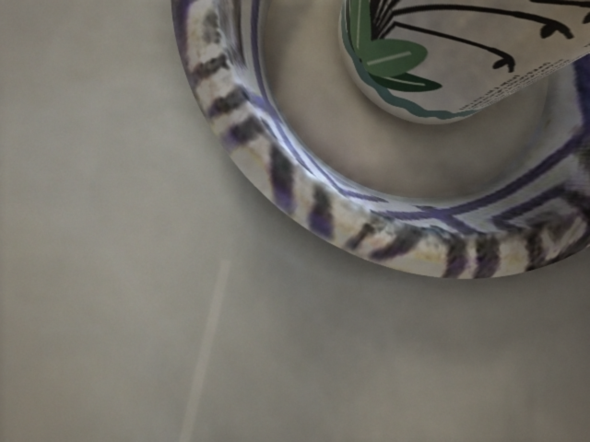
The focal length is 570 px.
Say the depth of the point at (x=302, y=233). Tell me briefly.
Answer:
I'd say 6.9in.
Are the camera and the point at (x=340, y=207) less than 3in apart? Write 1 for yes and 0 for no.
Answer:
0
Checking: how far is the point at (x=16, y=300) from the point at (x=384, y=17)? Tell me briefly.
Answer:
4.9in
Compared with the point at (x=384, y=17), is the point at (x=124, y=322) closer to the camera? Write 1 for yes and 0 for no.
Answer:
0
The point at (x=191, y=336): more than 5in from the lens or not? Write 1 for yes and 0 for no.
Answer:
1
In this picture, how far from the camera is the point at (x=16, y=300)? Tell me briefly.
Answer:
About 6.3in.
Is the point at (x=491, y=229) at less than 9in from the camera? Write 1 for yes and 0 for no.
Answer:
1
